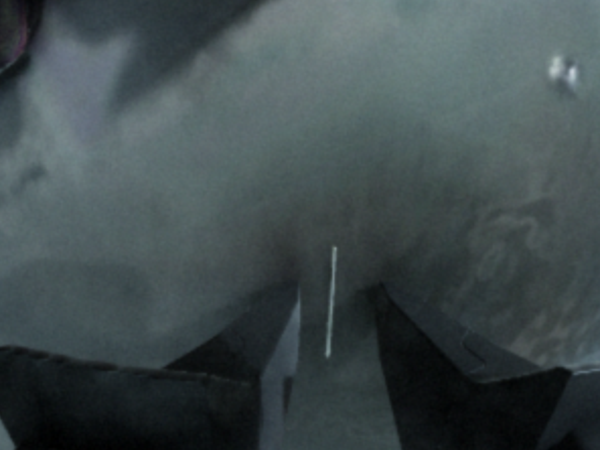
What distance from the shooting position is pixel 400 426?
0.267ft

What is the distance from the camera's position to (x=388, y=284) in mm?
102

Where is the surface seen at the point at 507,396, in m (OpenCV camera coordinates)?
(0.026, 0.021, 0.044)

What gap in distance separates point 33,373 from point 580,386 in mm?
57

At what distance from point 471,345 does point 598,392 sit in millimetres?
32

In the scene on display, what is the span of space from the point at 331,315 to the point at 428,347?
0.044 meters

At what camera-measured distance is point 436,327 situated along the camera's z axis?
7.5 centimetres

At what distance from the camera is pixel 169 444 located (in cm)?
3.7

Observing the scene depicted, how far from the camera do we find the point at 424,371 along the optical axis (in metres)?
0.070

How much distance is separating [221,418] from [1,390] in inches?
1.04

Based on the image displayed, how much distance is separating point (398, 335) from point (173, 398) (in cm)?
6.1

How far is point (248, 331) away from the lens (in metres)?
0.072

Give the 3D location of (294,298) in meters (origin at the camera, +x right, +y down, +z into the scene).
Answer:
(-0.001, 0.016, 0.091)

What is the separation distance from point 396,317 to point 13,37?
4.47 inches

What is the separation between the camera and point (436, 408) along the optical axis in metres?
0.064

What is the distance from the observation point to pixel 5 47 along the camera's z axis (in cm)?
7.7

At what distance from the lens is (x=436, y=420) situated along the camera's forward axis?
0.064m

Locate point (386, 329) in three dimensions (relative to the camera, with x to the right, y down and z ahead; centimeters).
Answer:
(2.0, 2.5, 9.4)
